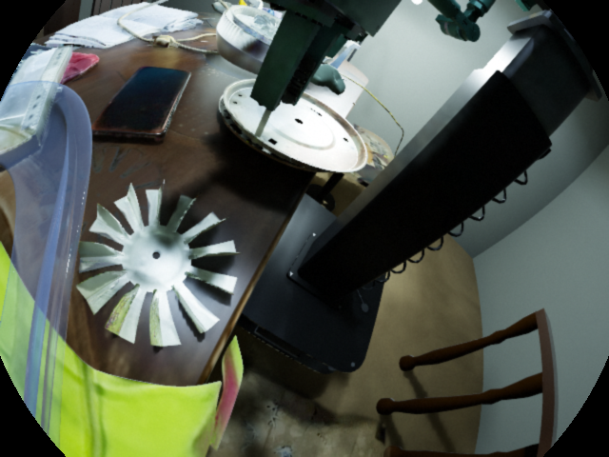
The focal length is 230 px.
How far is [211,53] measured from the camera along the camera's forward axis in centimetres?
29.9

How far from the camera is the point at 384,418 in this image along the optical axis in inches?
31.21

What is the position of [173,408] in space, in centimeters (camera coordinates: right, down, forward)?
(-5.9, 8.1, 6.7)

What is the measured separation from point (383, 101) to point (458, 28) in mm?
1472

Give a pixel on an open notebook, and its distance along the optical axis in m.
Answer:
[128, 39], 0.224 m

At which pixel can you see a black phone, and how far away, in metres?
(157, 103), 0.163 metres

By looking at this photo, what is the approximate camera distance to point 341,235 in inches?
17.25

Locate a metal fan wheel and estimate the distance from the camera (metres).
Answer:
(179, 255), 0.115 metres

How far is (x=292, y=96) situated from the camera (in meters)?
0.170

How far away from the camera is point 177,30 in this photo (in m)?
0.321

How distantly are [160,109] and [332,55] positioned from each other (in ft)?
1.552

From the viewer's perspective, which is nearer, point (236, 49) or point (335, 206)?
point (236, 49)

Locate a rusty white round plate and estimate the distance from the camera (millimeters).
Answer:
(328, 144), 246 millimeters

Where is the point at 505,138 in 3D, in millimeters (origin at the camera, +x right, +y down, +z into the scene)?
(272, -122, 205)

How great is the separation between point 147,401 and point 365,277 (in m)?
0.465

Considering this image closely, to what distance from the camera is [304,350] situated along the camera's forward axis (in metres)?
0.479

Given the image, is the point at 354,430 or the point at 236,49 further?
the point at 354,430

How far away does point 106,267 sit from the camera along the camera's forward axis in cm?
9.0

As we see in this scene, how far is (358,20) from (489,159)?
0.847 feet

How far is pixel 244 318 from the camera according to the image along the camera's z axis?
0.558 m

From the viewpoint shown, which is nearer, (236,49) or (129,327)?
(129,327)
